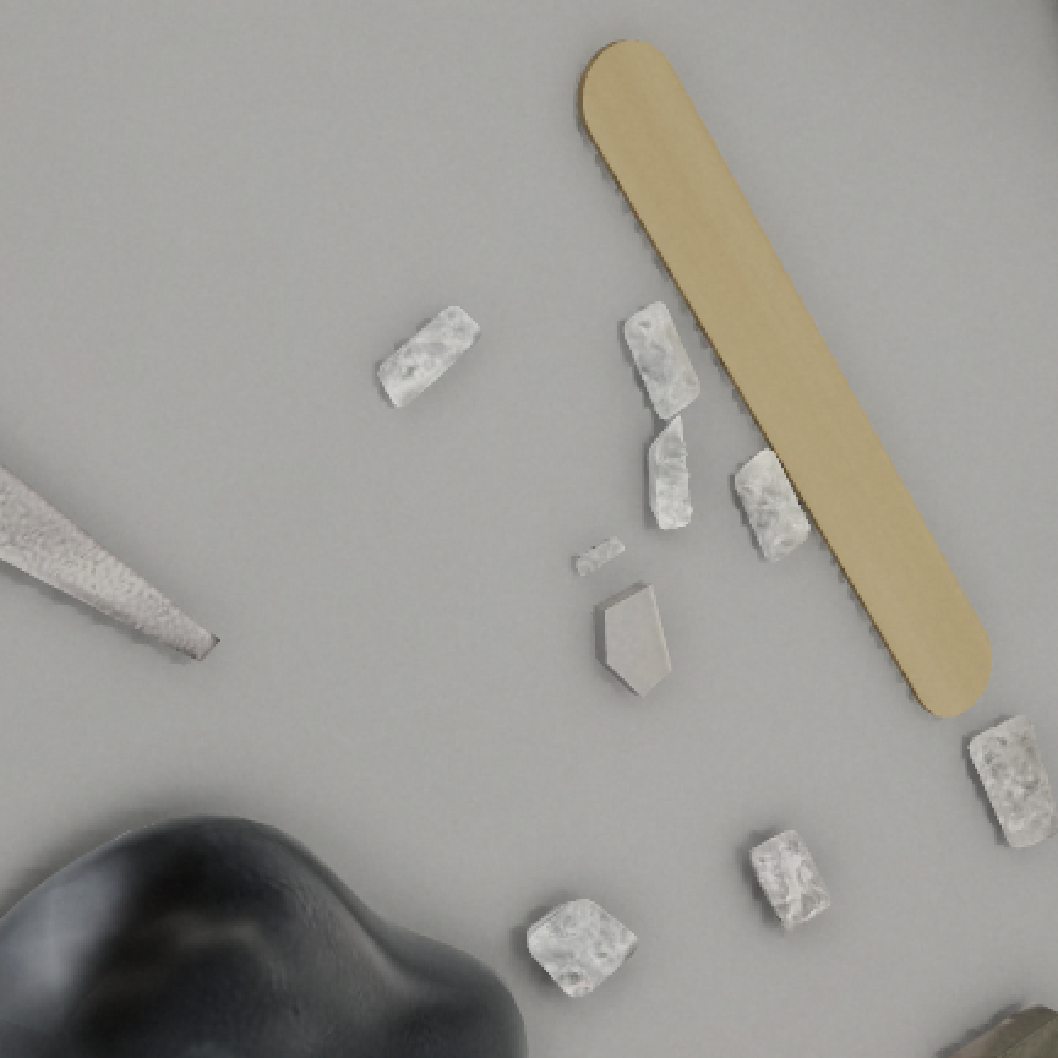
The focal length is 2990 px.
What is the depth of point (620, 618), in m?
0.506
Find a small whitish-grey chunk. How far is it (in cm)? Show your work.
Position in the image: (584, 941)
Edges: (547, 972), (609, 915)
Apparent span = sqrt((609 - 547)^2 + (972 - 915)^2) = 84 px
Actual span ≈ 1.5 cm
Depth = focal length * actual span / apparent span = 2990 * 1.5 / 84 = 53.4 cm
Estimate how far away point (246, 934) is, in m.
0.439
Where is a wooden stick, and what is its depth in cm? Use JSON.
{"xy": [836, 495], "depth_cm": 53.3}
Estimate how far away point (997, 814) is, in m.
0.574
